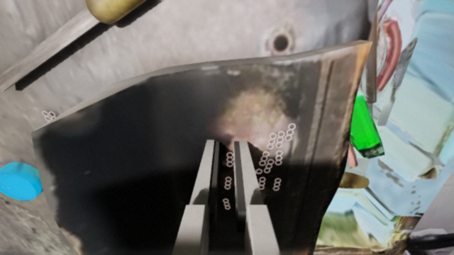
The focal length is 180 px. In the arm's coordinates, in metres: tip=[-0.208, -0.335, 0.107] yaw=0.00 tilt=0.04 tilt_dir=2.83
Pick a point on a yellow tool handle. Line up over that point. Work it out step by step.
Yellow tool handle: pixel (105, 11)
Where the gripper would land: (227, 135)
Error right in the image ≈ -0.051 m
Error up in the image ≈ 0.067 m
Image right, in the arm's axes = (cos(yaw), sin(yaw)) = (cos(0.00), sin(0.00)) = (1.000, 0.000)
Image up, in the arm's axes = (-sin(yaw), cos(yaw)) = (0.000, 1.000)
Move = error right × image right + error up × image up = -0.051 × (1.000, 0.000) + 0.067 × (0.000, 1.000) = (-0.051, 0.067) m
Goal = tip + move = (-0.208, -0.335) + (-0.051, 0.067) = (-0.259, -0.268) m
Distance to move = √((-0.051)² + 0.067²) = 0.084 m
Already lined up (within 0.02 m)? 0.084 ≥ 0.02, so no
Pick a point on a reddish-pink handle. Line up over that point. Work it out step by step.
Reddish-pink handle: pixel (383, 79)
Where the gripper would land: (227, 135)
Error right in the image ≈ 0.138 m
Error up in the image ≈ 0.019 m
Image right, in the arm's axes = (cos(yaw), sin(yaw)) = (cos(0.00), sin(0.00)) = (1.000, 0.000)
Image up, in the arm's axes = (-sin(yaw), cos(yaw)) = (0.000, 1.000)
Move = error right × image right + error up × image up = 0.138 × (1.000, 0.000) + 0.019 × (0.000, 1.000) = (0.138, 0.019) m
Goal = tip + move = (-0.208, -0.335) + (0.138, 0.019) = (-0.070, -0.316) m
Distance to move = √(0.138² + 0.019²) = 0.139 m
Already lined up (within 0.02 m)? 0.139 ≥ 0.02, so no
